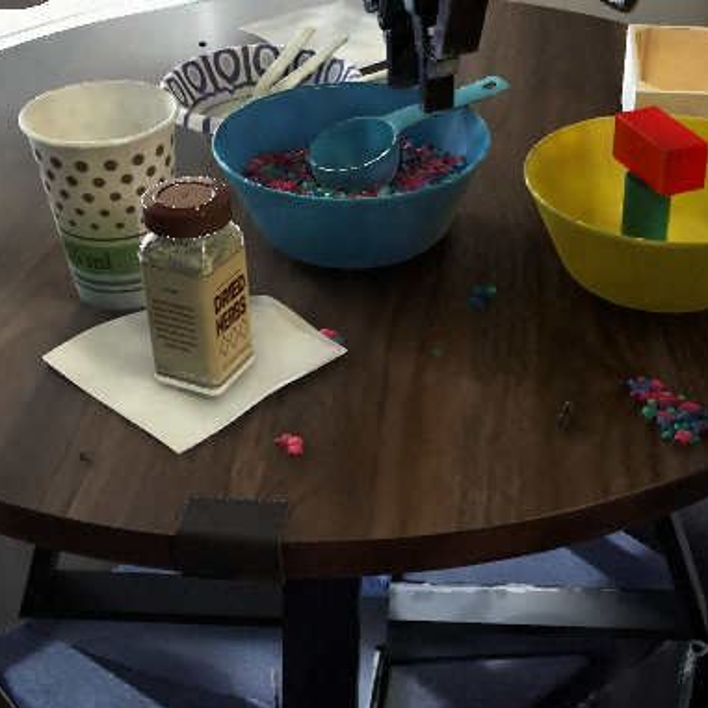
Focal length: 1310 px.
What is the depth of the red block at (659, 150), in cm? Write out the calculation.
Real span ≈ 6.7 cm
Edge pixels: (615, 120), (704, 182)
Span in the image = √((704 - 615)² + (182 - 120)²) = 108 px
Depth = focal length · real span / span in the image = 1310 · 6.7 / 108 = 81.3 cm
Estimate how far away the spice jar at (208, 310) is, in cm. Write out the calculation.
Real span ≈ 5.3 cm
Edge pixels: (147, 316), (248, 307)
Span in the image = √((248 - 147)² + (316 - 307)²) = 101 px
Depth = focal length · real span / span in the image = 1310 · 5.3 / 101 = 68.7 cm
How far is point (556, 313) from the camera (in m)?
0.787
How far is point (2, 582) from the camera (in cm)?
172.7
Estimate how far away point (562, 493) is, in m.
0.650
